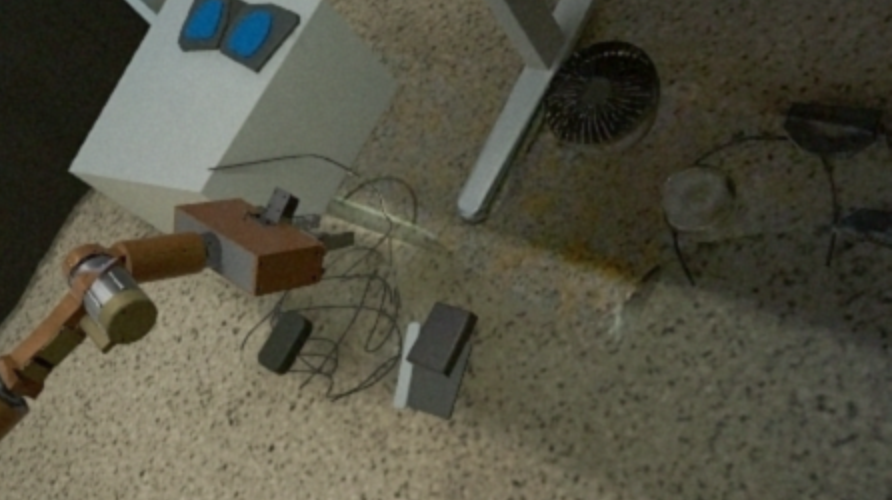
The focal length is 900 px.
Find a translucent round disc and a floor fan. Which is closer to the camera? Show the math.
Translucent round disc: pixel (685, 205), depth ≈ 141.9 cm
Floor fan: pixel (587, 117), depth ≈ 158.0 cm
Compare the depths: 141.9 < 158.0
Closer: translucent round disc
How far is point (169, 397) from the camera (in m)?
1.921
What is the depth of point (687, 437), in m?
1.330
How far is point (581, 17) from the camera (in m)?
1.752
